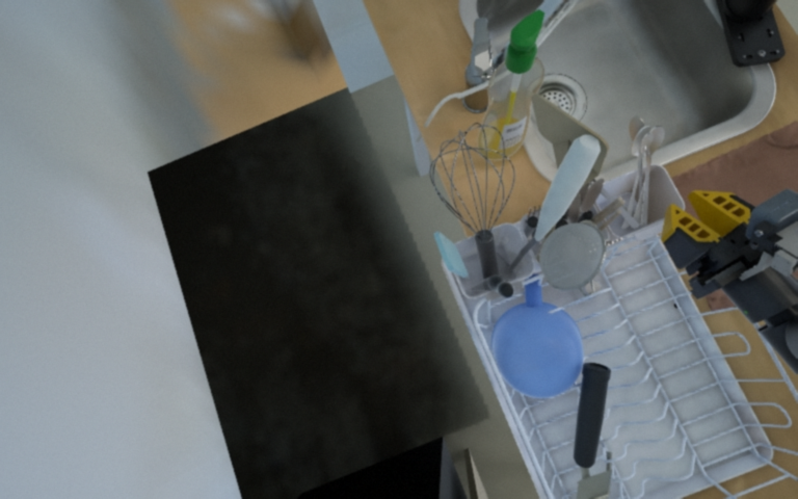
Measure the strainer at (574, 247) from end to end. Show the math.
Real size ≈ 7.9 cm
Endpoints: (561, 290), (582, 222)
Apparent size = √((582 − 561)² + (290 − 222)²) = 71 px
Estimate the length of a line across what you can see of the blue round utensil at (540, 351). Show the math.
Real size ≈ 12.4 cm
Endpoints: (505, 311), (570, 386)
Apparent size = √((570 − 505)² + (386 − 311)²) = 99 px
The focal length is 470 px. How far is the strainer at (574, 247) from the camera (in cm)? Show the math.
Distance = focal length × real size ÷ apparent size = 470 × 7.9 ÷ 71 = 52.3 cm
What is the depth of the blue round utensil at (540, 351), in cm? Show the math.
Distance = focal length × real size ÷ apparent size = 470 × 12.4 ÷ 99 = 58.9 cm
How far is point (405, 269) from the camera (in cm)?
163.8
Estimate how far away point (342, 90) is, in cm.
179.6
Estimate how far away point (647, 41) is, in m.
0.905
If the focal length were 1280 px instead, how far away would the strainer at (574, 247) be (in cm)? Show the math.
Distance = focal length × real size ÷ apparent size = 1280 × 7.9 ÷ 71 = 142.4 cm
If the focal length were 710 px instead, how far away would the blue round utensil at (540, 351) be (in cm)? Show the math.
Distance = focal length × real size ÷ apparent size = 710 × 12.4 ÷ 99 = 88.9 cm
